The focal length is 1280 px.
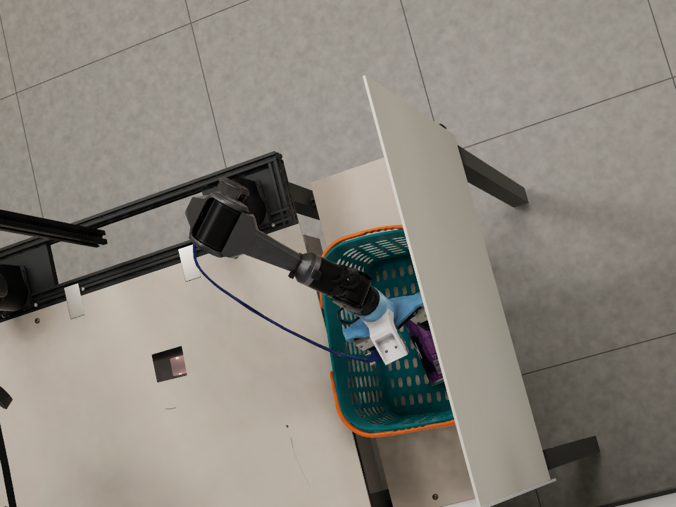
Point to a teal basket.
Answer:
(422, 416)

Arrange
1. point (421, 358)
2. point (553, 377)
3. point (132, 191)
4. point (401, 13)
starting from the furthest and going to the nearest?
point (132, 191)
point (401, 13)
point (553, 377)
point (421, 358)

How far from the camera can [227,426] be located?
2.546 metres

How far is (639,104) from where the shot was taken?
3.179 metres

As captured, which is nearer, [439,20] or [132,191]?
[439,20]

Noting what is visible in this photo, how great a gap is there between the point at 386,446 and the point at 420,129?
0.663 metres

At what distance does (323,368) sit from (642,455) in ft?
3.321

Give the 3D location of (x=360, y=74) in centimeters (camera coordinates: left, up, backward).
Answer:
(-6.1, 47.8, -344.0)

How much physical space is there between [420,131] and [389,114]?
0.186 meters

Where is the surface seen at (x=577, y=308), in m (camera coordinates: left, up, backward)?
(-0.591, -0.137, -3.187)

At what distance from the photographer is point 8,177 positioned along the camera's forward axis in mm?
3800

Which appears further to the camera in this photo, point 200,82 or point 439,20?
point 200,82

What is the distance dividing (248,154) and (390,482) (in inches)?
49.53

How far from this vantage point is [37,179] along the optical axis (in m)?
3.764

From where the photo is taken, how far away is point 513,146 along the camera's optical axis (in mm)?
3278

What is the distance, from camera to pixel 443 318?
208.4cm

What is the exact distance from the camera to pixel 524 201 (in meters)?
3.224

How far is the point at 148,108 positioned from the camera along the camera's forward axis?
3656 millimetres
